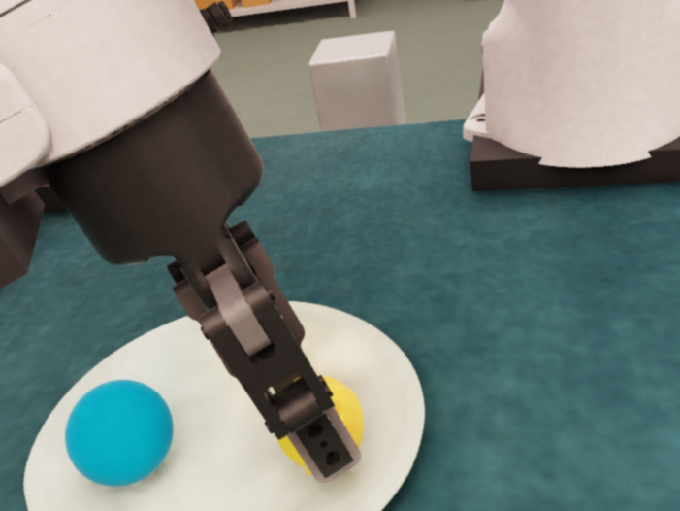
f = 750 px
Prompt: is pixel (264, 509) behind pixel (406, 272) depth-wise
a: No
b: Yes
Response: a: No

Prompt: is pixel (210, 386) behind the small blue ball at (97, 428) depth-wise
a: Yes
b: No
Response: a: Yes

Prompt: is pixel (659, 439) behind pixel (44, 102) depth-wise
a: Yes
b: No
Response: a: Yes

Prompt: is pixel (489, 457) behind pixel (137, 1) depth-wise
a: No
b: Yes
Response: b: Yes

Prompt: How far is pixel (489, 457) located from the small blue ball at (97, 428)?
a: 10.8 centimeters
b: 49.7 centimeters
c: 17.9 centimeters
d: 29.8 centimeters
Response: c: 17.9 centimeters

